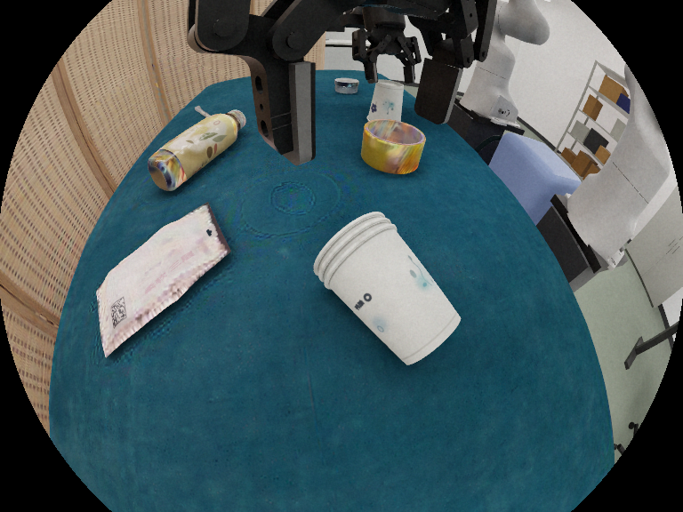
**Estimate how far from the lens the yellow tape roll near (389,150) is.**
0.284 metres

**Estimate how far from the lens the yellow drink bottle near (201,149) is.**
0.281 metres

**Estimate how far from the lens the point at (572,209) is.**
0.281 metres

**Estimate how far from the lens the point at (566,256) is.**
0.294 metres

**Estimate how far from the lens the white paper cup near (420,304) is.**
0.140 metres

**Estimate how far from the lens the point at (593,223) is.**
0.233 metres

